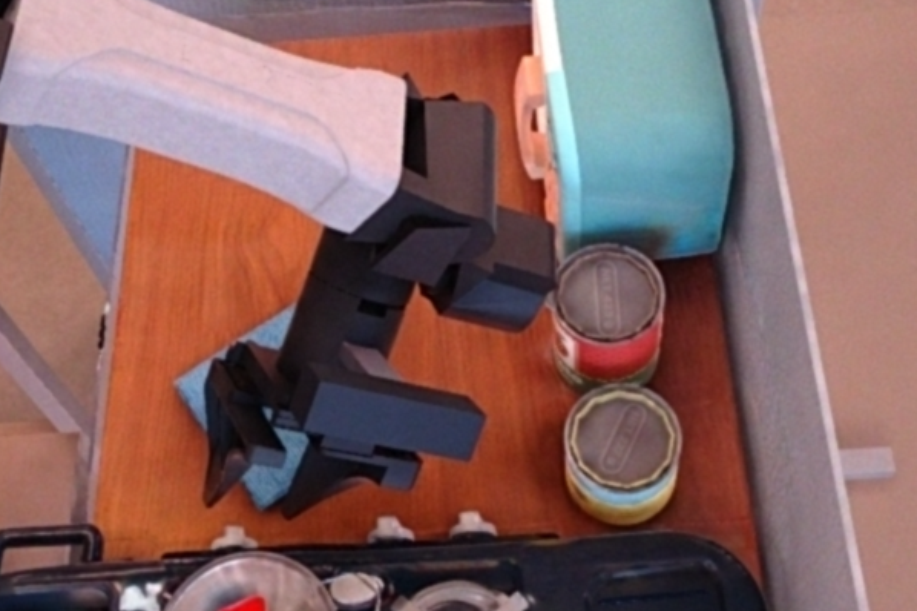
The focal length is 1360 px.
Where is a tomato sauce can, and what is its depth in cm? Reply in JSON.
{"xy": [588, 373], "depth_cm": 81.0}
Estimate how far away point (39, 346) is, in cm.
170.3
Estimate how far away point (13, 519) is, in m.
1.398
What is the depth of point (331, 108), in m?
0.614
